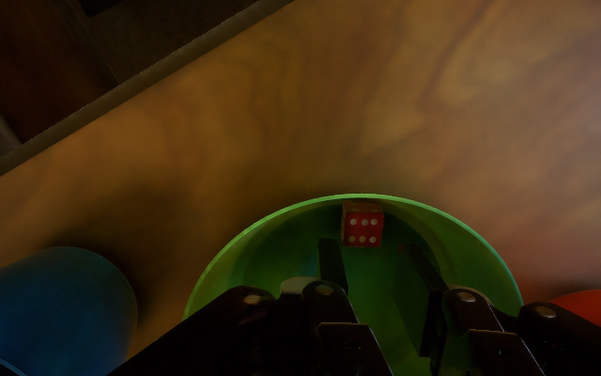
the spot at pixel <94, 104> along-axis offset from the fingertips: 3 inches
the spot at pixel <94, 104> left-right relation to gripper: left
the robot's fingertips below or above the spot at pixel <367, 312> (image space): above
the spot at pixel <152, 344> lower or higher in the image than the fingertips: lower
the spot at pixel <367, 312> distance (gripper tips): 2 inches
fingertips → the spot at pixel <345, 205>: 1 inch
